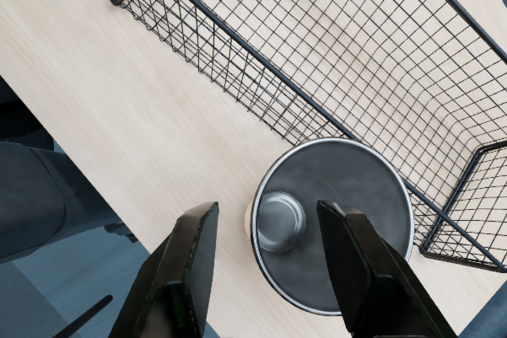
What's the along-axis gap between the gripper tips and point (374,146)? 14.9 cm
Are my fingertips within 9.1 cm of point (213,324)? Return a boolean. false
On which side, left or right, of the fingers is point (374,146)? right
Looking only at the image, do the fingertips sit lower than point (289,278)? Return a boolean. false
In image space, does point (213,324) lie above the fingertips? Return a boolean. false
